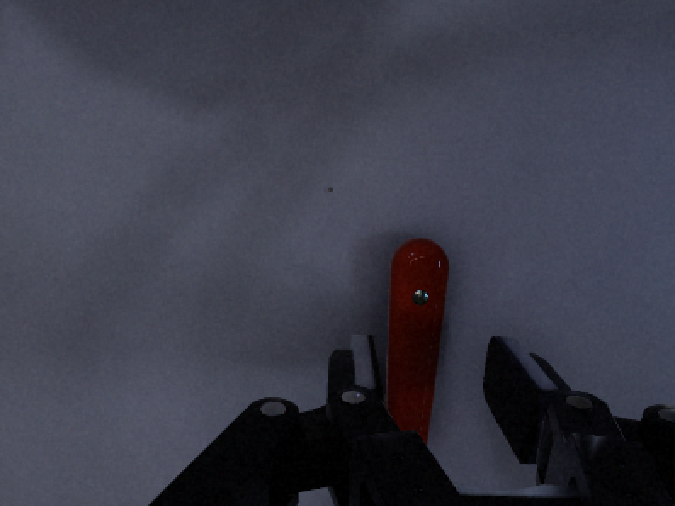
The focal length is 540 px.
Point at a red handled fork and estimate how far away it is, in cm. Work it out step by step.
Position in the image: (415, 403)
Edge pixels: (387, 339), (440, 341)
Size in pixels = √((440 − 387)² + (341 − 339)²) = 53 px
Physical size ≈ 1.6 cm
Distance from the camera = focal length × physical size ÷ size in pixels = 540 × 1.6 ÷ 53 = 16.3 cm
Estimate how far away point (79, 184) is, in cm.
16.4
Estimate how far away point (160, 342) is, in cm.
18.3
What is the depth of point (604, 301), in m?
0.176
